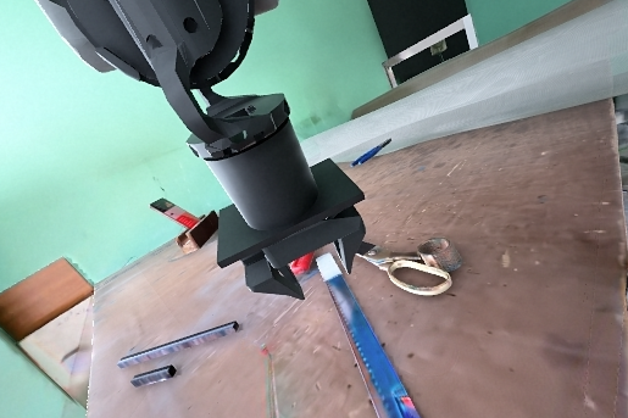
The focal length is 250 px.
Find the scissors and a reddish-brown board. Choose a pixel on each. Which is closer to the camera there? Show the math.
Scissors: at (445, 261), depth ≈ 26.4 cm
Reddish-brown board: at (22, 310), depth ≈ 78.7 cm
Compare the depths: 26.4 < 78.7
Closer: scissors
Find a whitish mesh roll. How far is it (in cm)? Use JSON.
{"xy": [624, 35], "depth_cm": 43.9}
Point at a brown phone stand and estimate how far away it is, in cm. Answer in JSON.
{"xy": [185, 243], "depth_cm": 76.5}
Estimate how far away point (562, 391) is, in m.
0.146
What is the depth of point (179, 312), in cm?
44.8
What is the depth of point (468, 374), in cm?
17.4
